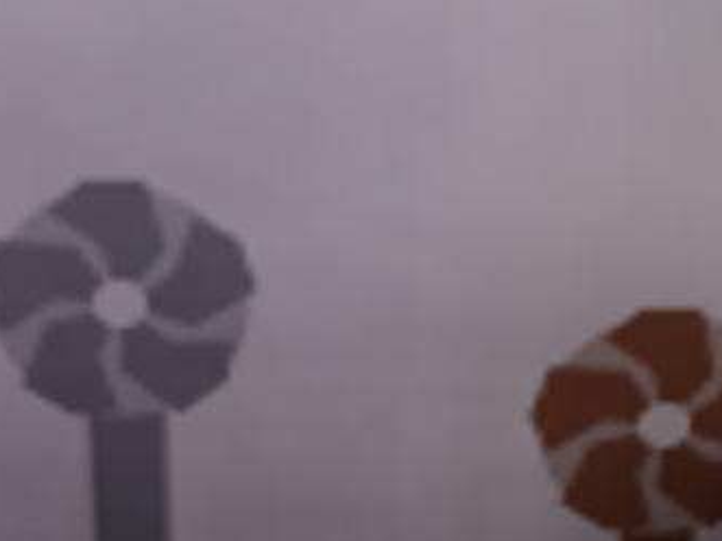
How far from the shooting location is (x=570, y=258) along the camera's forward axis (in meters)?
0.095

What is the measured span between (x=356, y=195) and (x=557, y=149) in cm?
1.2

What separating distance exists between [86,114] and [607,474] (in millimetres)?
38

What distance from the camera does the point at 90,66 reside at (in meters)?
0.090

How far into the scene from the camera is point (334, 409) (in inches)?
3.87

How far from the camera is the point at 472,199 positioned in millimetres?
94

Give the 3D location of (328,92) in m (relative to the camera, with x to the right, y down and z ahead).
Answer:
(-0.002, -0.010, 0.091)

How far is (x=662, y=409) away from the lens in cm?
9.9

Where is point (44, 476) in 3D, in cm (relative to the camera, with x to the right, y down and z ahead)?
(-1.9, 1.2, 9.9)

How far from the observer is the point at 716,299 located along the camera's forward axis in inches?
3.81

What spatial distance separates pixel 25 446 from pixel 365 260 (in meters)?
0.023

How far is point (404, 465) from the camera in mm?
100

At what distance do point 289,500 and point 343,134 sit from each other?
0.023 meters

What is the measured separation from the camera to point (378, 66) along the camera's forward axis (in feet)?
0.297

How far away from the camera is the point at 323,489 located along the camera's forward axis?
100mm

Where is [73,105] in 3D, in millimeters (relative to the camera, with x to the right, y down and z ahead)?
(-16, -9, 91)

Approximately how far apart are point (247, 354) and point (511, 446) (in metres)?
0.017
